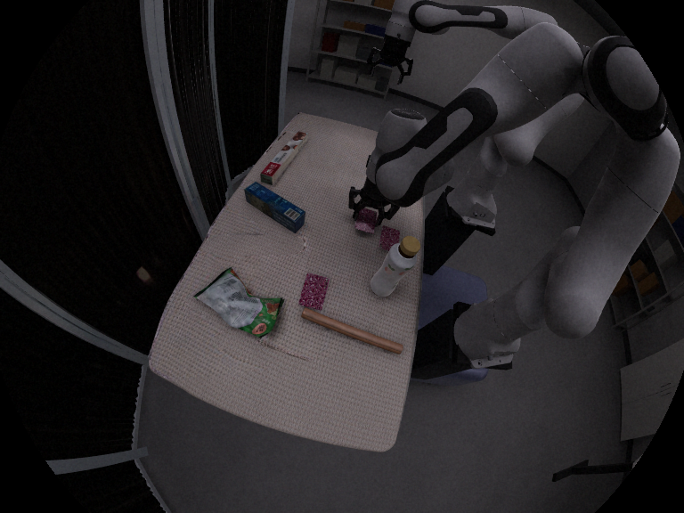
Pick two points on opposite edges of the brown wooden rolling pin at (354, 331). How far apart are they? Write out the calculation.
Physical size ~ 23.9 cm
Endpoints: (302, 312), (402, 350)
Apparent size = sqrt((402 - 302)**2 + (350 - 312)**2) = 107 px
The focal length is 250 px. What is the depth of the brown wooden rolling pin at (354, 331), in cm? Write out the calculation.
Depth = focal length * physical size / apparent size = 250 * 23.9 / 107 = 55.8 cm
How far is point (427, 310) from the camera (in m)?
1.050
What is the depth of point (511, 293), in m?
0.422
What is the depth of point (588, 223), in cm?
23.2
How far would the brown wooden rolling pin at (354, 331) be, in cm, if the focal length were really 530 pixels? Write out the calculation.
Depth = focal length * physical size / apparent size = 530 * 23.9 / 107 = 118.4 cm
